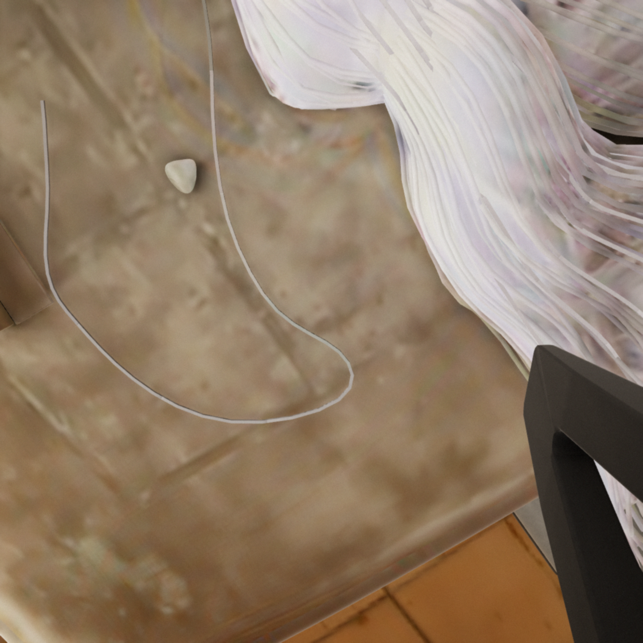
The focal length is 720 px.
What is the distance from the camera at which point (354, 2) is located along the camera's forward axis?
0.549ft

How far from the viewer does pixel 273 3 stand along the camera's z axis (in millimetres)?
173

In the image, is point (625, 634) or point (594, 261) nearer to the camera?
point (625, 634)

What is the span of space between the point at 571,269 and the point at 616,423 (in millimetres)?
105

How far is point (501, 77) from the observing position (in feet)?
0.515

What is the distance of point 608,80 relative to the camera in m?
0.192

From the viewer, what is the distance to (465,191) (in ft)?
0.549

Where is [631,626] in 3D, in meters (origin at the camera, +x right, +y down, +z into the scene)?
(0.040, 0.039, 0.092)

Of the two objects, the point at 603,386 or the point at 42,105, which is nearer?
the point at 603,386

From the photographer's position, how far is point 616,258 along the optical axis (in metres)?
0.184

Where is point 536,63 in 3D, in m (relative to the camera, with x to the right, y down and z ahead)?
(0.049, -0.059, 0.163)

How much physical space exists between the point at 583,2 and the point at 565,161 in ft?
0.161

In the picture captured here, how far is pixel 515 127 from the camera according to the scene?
16.0 centimetres

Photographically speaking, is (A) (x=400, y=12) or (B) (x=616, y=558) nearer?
(B) (x=616, y=558)

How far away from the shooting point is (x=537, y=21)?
190 millimetres

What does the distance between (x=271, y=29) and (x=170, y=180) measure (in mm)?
61

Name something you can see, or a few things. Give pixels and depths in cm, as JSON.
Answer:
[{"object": "long thread", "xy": [114, 361], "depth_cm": 23.1}]

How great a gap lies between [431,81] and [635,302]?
3.27 inches
